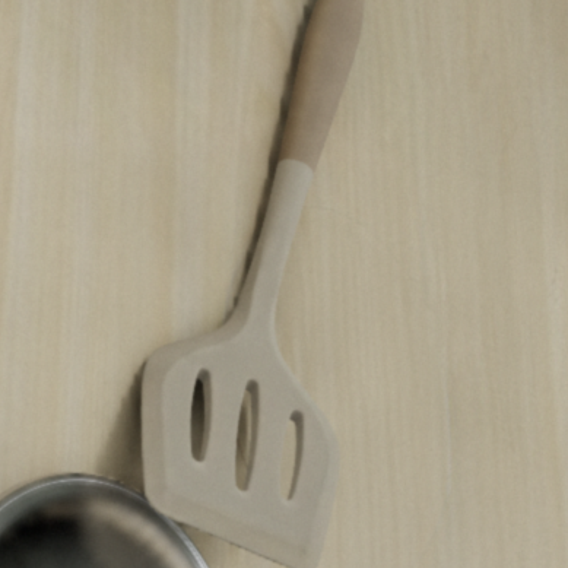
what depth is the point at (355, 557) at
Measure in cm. 60.7
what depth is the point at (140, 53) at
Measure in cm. 57.1
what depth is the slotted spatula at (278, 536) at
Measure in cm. 49.2
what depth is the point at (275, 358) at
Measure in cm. 56.0
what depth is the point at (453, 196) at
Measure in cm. 74.3
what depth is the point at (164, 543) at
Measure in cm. 50.7
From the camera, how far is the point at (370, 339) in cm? 65.3
